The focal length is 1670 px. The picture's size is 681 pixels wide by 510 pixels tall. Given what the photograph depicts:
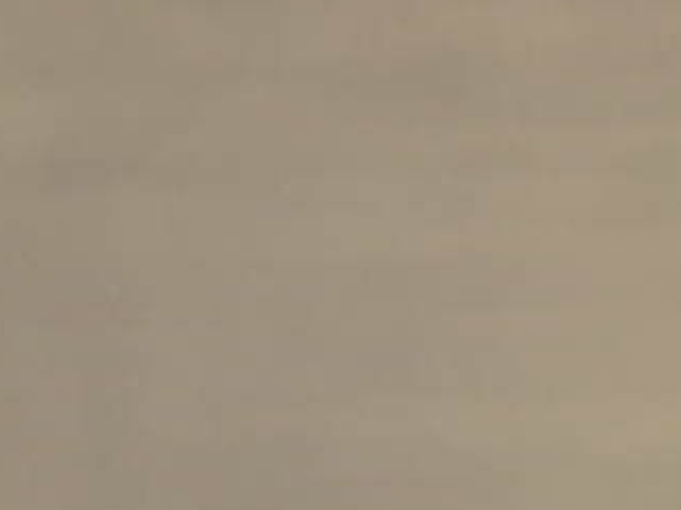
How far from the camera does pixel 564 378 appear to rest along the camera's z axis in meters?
0.18

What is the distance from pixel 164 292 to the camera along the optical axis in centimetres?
17.6

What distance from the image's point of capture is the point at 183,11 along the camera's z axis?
0.540 ft

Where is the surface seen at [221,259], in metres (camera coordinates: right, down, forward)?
(-0.012, 0.000, 0.174)

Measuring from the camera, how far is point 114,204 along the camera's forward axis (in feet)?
0.56

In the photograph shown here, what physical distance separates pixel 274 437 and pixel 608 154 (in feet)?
0.15

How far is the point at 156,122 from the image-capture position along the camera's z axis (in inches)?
6.64

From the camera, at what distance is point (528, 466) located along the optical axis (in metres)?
0.18

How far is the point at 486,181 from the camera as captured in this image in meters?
0.17

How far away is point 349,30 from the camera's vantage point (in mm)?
165

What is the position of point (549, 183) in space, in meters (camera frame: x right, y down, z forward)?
(0.021, -0.007, 0.170)

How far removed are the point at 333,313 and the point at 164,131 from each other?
2.6cm

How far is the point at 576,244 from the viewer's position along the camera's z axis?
17.2 centimetres

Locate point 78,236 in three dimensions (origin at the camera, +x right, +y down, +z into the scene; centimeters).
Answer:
(-2.7, -0.2, 17.3)
